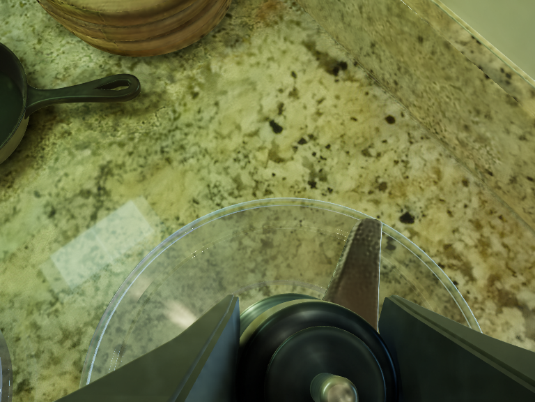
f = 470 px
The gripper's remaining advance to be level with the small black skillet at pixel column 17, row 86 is 34.6 cm.
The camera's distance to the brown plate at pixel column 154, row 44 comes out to 43.8 cm.
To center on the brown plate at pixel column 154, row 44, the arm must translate left.
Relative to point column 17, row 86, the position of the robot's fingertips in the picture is lower.
